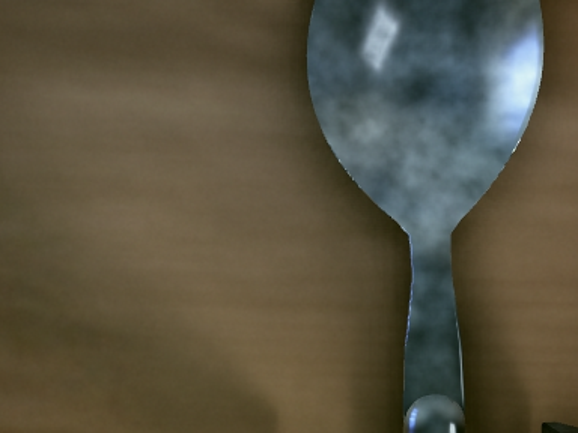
Prompt: Depth to the spoon at (419, 62), please. (in centimetres) Roughly is fine. Don't use digits.
Response: fifteen centimetres

Prompt: Report the depth value at point (444, 360). (in centimetres) Roughly is fine. Don't use digits.
Response: fourteen centimetres

Prompt: Straight-line distance, the spoon at (419, 62) to point (321, 339), in centimetres? Roughly is fine. Don't use digits.
Response: six centimetres

